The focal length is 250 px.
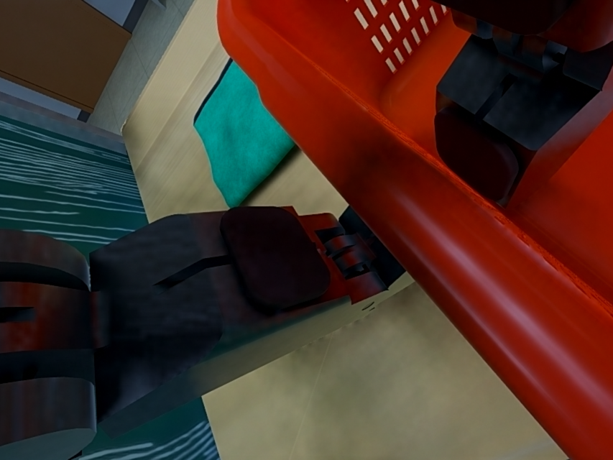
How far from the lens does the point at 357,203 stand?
0.063 meters

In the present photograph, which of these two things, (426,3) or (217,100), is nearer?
(426,3)

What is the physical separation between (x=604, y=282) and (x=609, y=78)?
0.110m

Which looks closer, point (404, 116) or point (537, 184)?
point (537, 184)

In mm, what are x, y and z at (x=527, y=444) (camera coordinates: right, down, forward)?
(137, 133, 142)

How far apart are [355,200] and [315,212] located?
0.191m

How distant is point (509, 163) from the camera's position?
60mm

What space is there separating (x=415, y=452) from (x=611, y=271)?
175mm

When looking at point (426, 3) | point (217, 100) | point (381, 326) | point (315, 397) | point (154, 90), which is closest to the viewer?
point (426, 3)

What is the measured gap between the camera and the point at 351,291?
0.072 meters

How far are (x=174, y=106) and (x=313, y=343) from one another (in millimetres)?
441

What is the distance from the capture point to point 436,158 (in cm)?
14.0

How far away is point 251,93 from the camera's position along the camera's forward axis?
279mm

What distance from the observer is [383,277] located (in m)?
0.084

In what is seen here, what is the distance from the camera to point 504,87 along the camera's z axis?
59 mm

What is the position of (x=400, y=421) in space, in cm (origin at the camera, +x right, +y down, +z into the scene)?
(7.3, 14.7, 18.5)

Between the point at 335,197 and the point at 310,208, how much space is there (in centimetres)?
3.1

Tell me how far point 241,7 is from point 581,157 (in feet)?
0.541

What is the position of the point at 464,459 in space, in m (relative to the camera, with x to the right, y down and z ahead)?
(0.108, 0.155, 0.159)

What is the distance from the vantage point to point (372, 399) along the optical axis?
0.199 m

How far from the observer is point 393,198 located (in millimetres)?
56

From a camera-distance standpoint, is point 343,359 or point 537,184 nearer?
point 537,184

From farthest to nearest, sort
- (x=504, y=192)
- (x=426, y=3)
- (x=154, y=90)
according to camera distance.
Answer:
(x=154, y=90)
(x=426, y=3)
(x=504, y=192)
